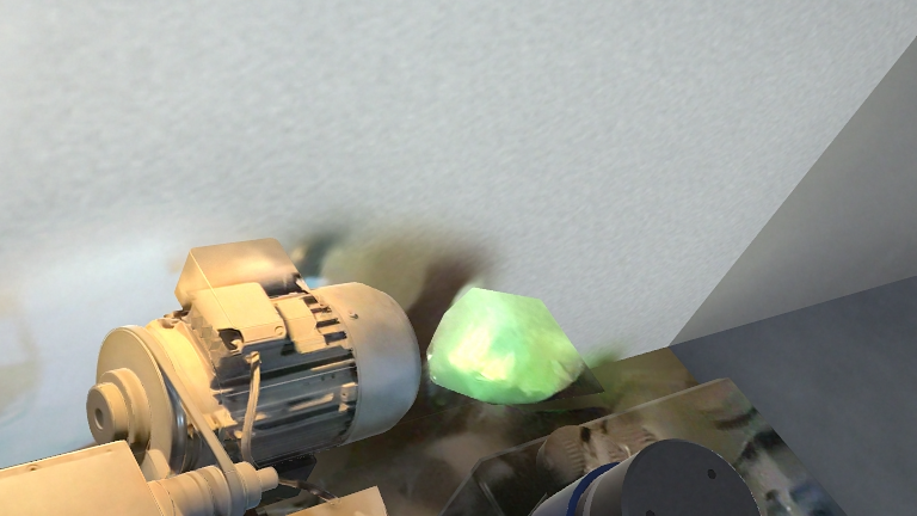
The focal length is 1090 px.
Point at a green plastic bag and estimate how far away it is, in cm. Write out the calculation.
Position in the image: (517, 338)
Edges: (432, 337), (586, 364)
Size in the image = √((586 - 432)² + (364 - 337)²) = 156 px
Real size ≈ 26.0 cm
Distance from the camera = focal length · real size / size in the image = 1090 · 26.0 / 156 = 181.7 cm
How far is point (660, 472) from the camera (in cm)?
47.2
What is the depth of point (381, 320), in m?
1.217
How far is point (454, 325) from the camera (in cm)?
168.3
